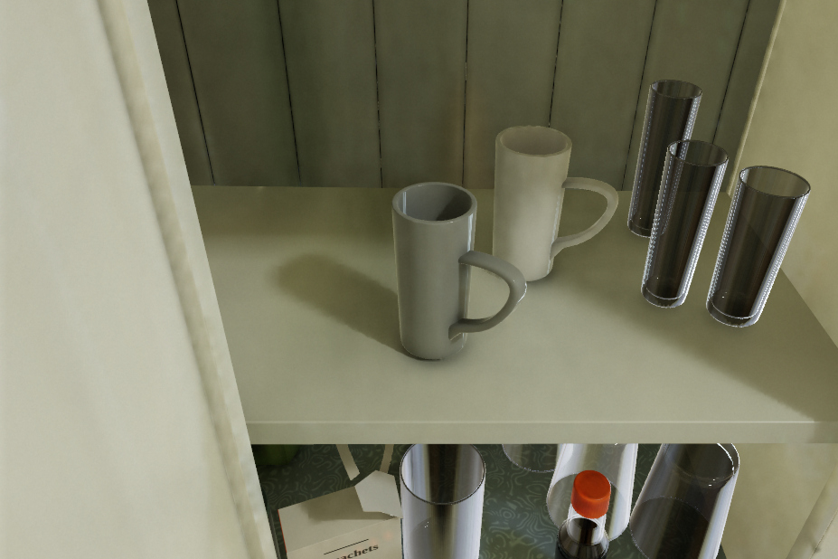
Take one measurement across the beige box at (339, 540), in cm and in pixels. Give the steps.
True span ≈ 9.4 cm
Endpoints: (286, 552), (400, 528)
Apparent span = √((400 - 286)² + (552 - 528)²) = 116 px
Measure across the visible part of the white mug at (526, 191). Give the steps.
True span ≈ 9.2 cm
Endpoints: (495, 156), (574, 245)
Apparent span = √((574 - 495)² + (245 - 156)²) = 119 px
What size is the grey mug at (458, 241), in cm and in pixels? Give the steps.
True span ≈ 11.0 cm
Endpoints: (455, 184), (465, 340)
Apparent span = √((465 - 455)² + (340 - 184)²) = 156 px
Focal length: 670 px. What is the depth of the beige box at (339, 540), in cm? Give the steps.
Distance from the camera = focal length · true span / apparent span = 670 · 9.4 / 116 = 54.3 cm
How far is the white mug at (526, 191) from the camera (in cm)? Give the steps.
Distance from the camera = focal length · true span / apparent span = 670 · 9.2 / 119 = 51.8 cm
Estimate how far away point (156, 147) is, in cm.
23.7
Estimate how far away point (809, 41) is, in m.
0.53
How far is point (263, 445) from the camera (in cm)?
73.2
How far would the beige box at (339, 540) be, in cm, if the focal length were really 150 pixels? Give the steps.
Distance from the camera = focal length · true span / apparent span = 150 · 9.4 / 116 = 12.2 cm
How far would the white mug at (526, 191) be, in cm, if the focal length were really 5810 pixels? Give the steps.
Distance from the camera = focal length · true span / apparent span = 5810 · 9.2 / 119 = 449.2 cm
